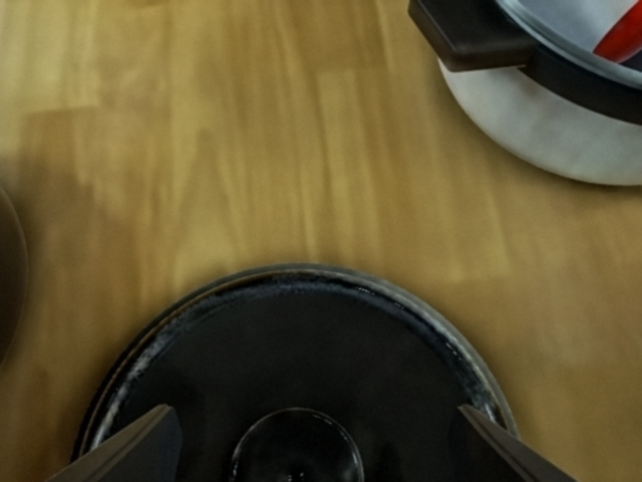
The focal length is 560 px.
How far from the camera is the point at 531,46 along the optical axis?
0.484 ft

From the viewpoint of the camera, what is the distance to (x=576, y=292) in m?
0.180

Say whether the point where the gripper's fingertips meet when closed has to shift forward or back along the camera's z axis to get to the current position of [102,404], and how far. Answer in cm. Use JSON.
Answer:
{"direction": "forward", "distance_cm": 4.2}

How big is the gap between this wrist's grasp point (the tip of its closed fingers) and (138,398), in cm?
6.3

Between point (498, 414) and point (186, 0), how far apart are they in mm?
189

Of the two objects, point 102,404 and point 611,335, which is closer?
point 102,404

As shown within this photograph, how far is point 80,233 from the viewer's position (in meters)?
0.187

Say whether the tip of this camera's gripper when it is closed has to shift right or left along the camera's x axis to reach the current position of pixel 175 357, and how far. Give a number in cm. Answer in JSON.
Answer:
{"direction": "left", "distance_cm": 3.9}

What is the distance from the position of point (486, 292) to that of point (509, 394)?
3.2cm

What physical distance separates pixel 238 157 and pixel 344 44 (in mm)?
62

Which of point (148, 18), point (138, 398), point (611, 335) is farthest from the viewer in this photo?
point (148, 18)

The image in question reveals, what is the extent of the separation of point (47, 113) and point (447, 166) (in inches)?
5.70

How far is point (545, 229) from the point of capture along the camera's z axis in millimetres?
188

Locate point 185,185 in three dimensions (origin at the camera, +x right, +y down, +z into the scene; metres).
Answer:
(-0.047, -0.019, 0.194)

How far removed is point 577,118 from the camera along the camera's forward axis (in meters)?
0.161

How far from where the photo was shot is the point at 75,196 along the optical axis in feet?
0.630

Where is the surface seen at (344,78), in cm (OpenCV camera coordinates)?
(0.9, -6.0, 21.0)

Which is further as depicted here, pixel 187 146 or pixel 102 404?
pixel 187 146

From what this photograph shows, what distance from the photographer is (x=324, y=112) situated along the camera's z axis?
0.205m

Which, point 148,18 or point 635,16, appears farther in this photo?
point 148,18

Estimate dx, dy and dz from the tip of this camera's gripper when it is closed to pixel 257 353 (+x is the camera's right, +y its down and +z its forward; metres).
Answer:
(-0.016, -0.004, 0.045)

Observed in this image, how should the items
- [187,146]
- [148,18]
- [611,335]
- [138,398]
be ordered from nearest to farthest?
[138,398] < [611,335] < [187,146] < [148,18]

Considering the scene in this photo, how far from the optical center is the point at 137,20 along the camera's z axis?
220mm

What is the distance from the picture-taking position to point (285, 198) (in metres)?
0.192

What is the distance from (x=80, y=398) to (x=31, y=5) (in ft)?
0.513

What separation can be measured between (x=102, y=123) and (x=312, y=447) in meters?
0.139

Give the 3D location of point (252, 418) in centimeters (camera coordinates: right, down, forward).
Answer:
(-1.8, 4.7, 14.9)
